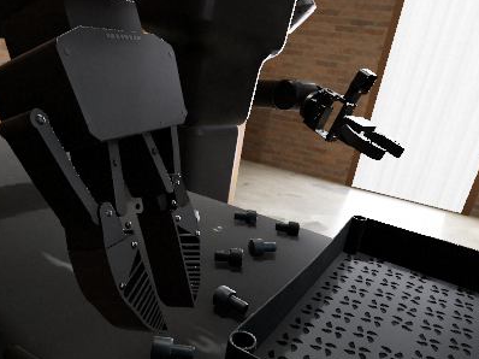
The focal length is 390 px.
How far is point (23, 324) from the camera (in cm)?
31.4
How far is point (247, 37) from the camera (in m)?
0.761
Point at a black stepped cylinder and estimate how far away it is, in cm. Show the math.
Pixel: (219, 299)
Opposite edges: (214, 292), (246, 310)
Apparent size = √((246 - 214)² + (310 - 292)²) = 37 px
Physical size ≈ 3.3 cm
Depth = focal length × physical size / apparent size = 390 × 3.3 / 37 = 34.8 cm
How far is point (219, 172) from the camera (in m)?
0.910
